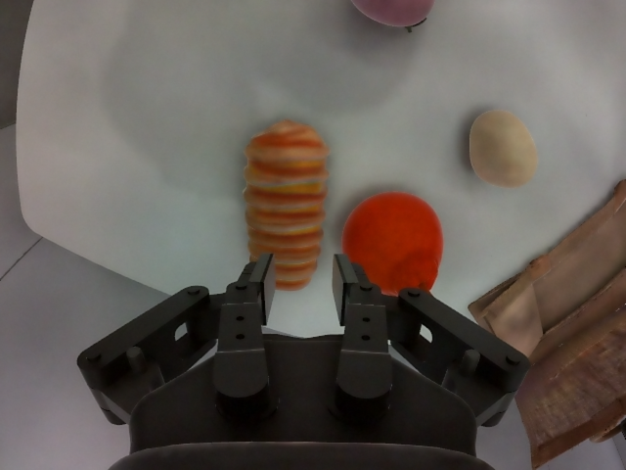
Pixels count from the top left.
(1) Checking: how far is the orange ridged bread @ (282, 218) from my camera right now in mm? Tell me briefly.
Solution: Its depth is about 209 mm.
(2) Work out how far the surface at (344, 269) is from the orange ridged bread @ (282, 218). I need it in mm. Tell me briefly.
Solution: My estimate is 89 mm.
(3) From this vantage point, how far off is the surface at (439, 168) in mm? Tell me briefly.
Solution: That's 228 mm.
